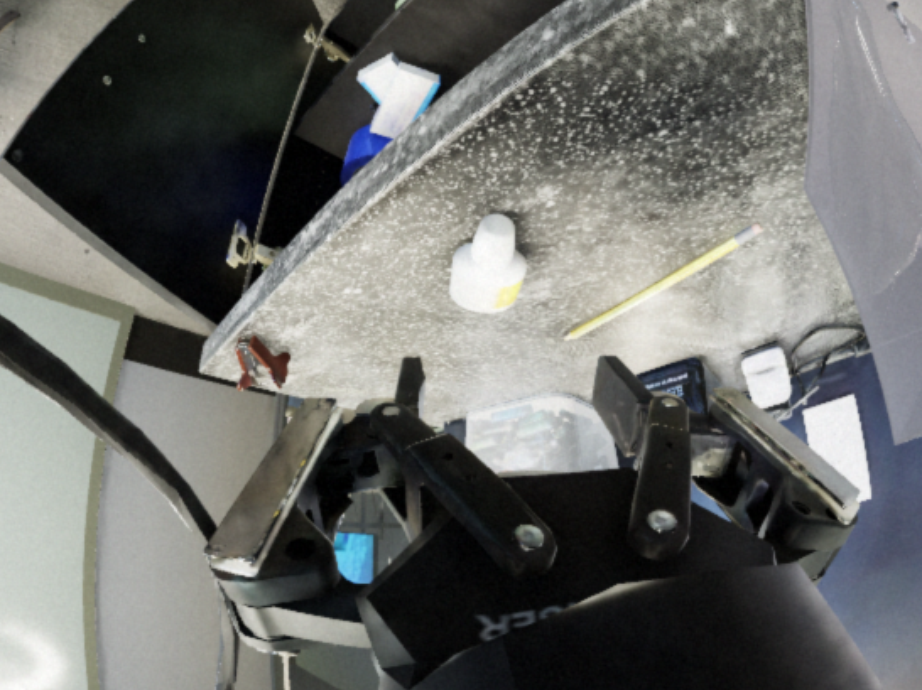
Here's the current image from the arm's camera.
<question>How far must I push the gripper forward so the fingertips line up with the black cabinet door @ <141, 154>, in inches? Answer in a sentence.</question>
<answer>Along where the gripper points, the separation between its tips and the black cabinet door @ <141, 154> is 8.2 inches.</answer>
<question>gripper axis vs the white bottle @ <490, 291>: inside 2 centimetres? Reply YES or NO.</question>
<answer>YES.</answer>
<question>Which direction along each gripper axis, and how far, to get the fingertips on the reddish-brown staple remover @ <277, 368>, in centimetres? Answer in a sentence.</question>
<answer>In the end effector's own frame, reaching the reddish-brown staple remover @ <277, 368> takes a move of 16.7 centimetres to the left, 8.7 centimetres down and 18.7 centimetres forward.</answer>
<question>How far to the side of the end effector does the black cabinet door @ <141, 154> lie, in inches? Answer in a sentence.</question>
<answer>The lateral shift required before the jaws line up with the black cabinet door @ <141, 154> is 11.7 inches to the left.</answer>
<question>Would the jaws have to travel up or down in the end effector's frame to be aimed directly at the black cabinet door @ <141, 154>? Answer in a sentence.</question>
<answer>For pointing at the black cabinet door @ <141, 154>, the required vertical shift in the gripper frame is up.</answer>
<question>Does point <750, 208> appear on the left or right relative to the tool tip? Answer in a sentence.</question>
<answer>Point <750, 208> lies to the gripper's right.</answer>
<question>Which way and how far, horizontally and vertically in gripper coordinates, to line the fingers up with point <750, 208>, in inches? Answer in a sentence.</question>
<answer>To center point <750, 208> on the tool axis, the gripper moves 6.1 inches to the right and 2.8 inches up.</answer>
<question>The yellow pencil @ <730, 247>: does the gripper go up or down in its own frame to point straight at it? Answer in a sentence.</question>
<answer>In the gripper's own frame, the vertical direction toward the yellow pencil @ <730, 247> is up.</answer>
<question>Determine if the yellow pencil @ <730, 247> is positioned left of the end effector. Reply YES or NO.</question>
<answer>NO.</answer>
